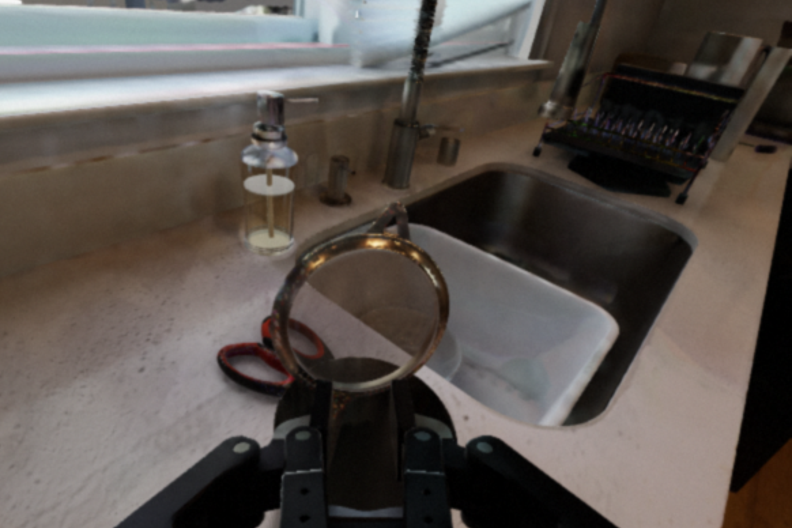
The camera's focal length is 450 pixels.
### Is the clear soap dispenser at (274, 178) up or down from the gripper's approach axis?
Up

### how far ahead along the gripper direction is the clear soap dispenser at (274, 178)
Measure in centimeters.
About 34.4cm

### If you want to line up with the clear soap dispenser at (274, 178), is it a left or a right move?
Left

